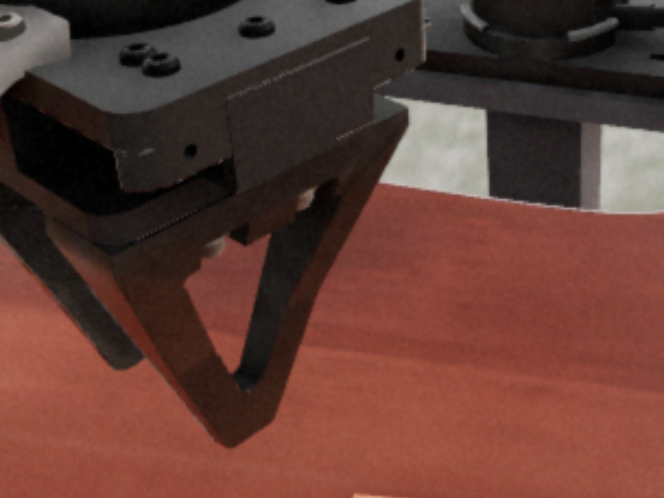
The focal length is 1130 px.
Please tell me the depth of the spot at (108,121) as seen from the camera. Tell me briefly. 6.4 inches from the camera.
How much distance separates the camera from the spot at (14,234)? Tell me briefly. Around 9.4 inches.
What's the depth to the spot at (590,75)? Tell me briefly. Its depth is about 17.1 inches.
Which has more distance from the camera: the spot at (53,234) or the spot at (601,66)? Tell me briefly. It would be the spot at (601,66).
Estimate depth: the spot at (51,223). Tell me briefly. The depth is 7.5 inches.
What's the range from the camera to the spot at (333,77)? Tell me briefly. Somewhere near 7.2 inches.
